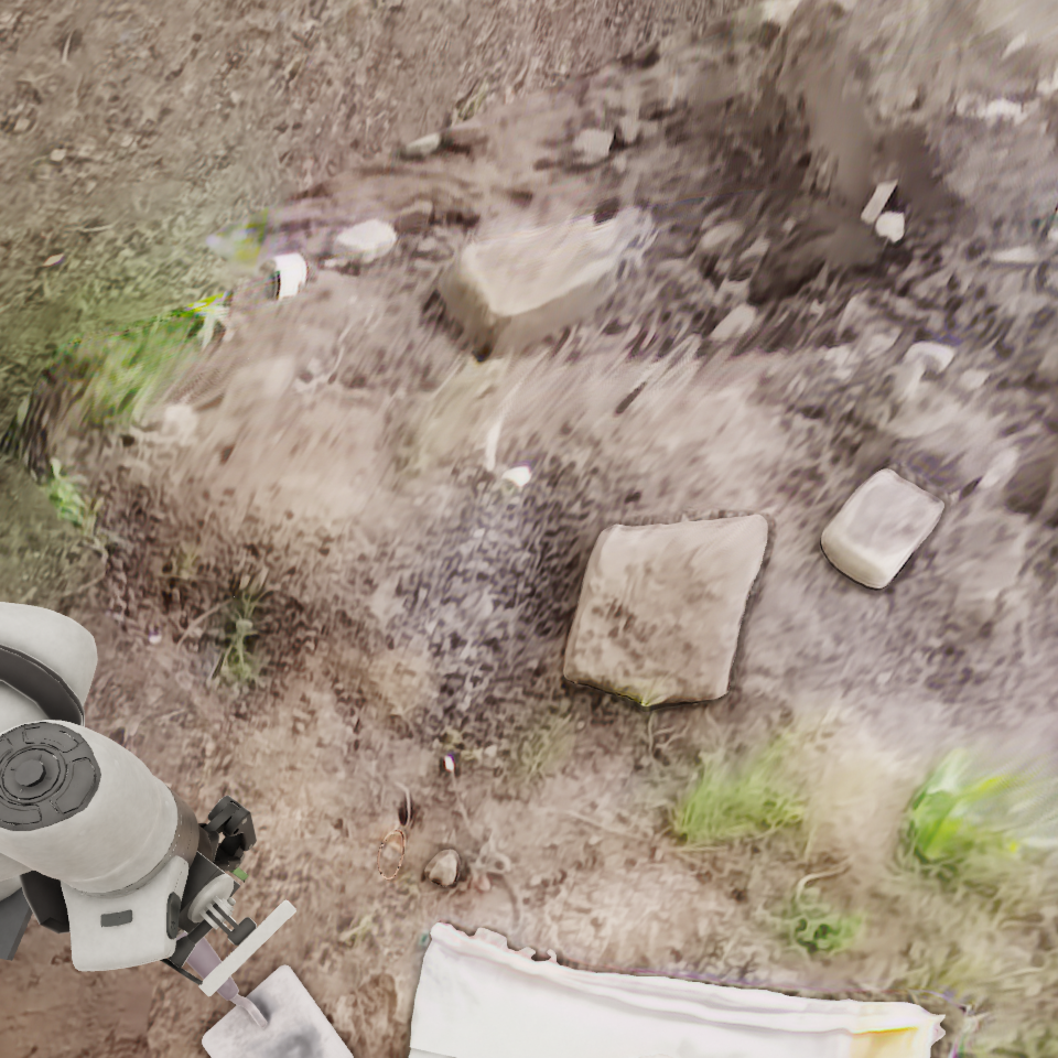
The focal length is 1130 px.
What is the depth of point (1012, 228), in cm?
171.7
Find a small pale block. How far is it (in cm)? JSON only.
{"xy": [850, 540], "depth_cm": 143.0}
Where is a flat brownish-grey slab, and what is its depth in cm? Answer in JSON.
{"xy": [679, 574], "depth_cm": 138.7}
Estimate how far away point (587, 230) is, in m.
1.950
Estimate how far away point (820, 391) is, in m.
1.621
